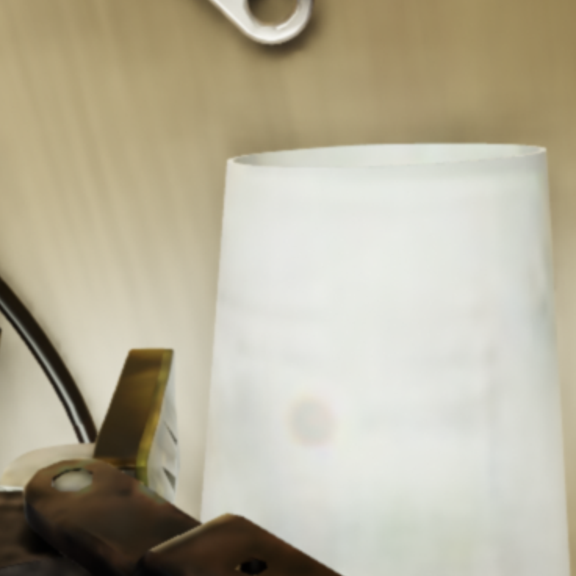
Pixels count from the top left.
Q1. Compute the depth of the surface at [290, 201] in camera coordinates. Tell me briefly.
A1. Maybe 16.7 centimetres.

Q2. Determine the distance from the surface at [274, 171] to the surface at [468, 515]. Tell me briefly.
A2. 6.7 centimetres or so.

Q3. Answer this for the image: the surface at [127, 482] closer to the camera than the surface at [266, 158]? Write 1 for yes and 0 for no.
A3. 1

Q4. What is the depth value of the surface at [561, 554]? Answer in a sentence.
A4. It's 18.4 centimetres away.

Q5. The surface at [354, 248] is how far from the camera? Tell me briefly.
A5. About 16.3 centimetres.

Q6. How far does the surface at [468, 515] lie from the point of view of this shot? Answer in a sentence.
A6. I'd estimate 16.8 centimetres.

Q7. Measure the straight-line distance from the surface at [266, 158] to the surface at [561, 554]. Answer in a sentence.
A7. I get 9.6 centimetres.

